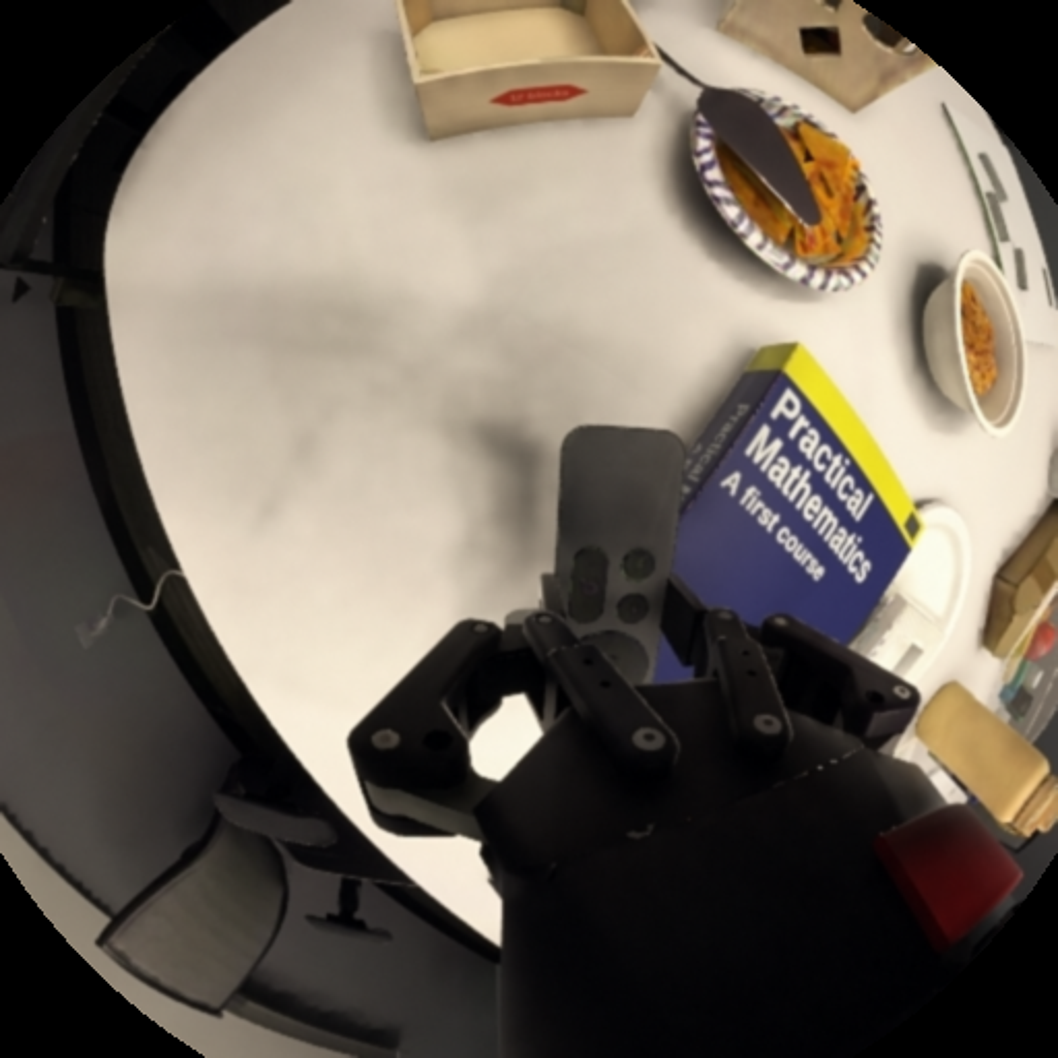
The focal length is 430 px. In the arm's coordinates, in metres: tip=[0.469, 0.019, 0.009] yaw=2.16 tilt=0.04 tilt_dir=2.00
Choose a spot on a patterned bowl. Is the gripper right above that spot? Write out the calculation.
Patterned bowl: pixel (821, 275)
Going straight down, the gripper lands at: (574, 529)
Gap right in the image ≈ 0.139 m
Gap up in the image ≈ 0.169 m
Image right, in the arm's axes = (cos(yaw), sin(yaw)) = (cos(2.16), sin(2.16)) = (-0.556, 0.831)
Image up, in the arm's axes = (-sin(yaw), cos(yaw)) = (-0.831, -0.556)
Move = gap right × image right + gap up × image up = 0.139 × (-0.556, 0.831) + 0.169 × (-0.831, -0.556) = (-0.218, 0.022) m
Target = tip + move = (0.469, 0.019) + (-0.218, 0.022) = (0.251, 0.041) m
Distance to move = √((-0.218)² + 0.022²) = 0.219 m
Lined up (within 0.02 m)? 0.219 ≥ 0.02, so no
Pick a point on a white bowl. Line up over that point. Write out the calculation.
White bowl: pixel (992, 422)
Going straight down, the gripper lands at: (574, 529)
Gap right in the image ≈ 0.355 m
Gap up in the image ≈ 0.112 m
Image right, in the arm's axes = (cos(yaw), sin(yaw)) = (cos(2.16), sin(2.16)) = (-0.556, 0.831)
Image up, in the arm's axes = (-sin(yaw), cos(yaw)) = (-0.831, -0.556)
Move = gap right × image right + gap up × image up = 0.355 × (-0.556, 0.831) + 0.112 × (-0.831, -0.556) = (-0.290, 0.233) m
Target = tip + move = (0.469, 0.019) + (-0.290, 0.233) = (0.179, 0.252) m
Distance to move = √((-0.290)² + 0.233²) = 0.372 m
Lined up already (within 0.02 m)? 0.372 ≥ 0.02, so no
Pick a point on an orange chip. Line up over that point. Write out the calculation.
Orange chip: pixel (829, 156)
Going straight down, the gripper lands at: (574, 529)
Gap right in the image ≈ 0.163 m
Gap up in the image ≈ 0.270 m
Image right, in the arm's axes = (cos(yaw), sin(yaw)) = (cos(2.16), sin(2.16)) = (-0.556, 0.831)
Image up, in the arm's axes = (-sin(yaw), cos(yaw)) = (-0.831, -0.556)
Move = gap right × image right + gap up × image up = 0.163 × (-0.556, 0.831) + 0.270 × (-0.831, -0.556) = (-0.315, -0.015) m
Target = tip + move = (0.469, 0.019) + (-0.315, -0.015) = (0.154, 0.004) m
Distance to move = √((-0.315)² + (-0.015)²) = 0.315 m
Lined up already (within 0.02 m)? 0.315 ≥ 0.02, so no
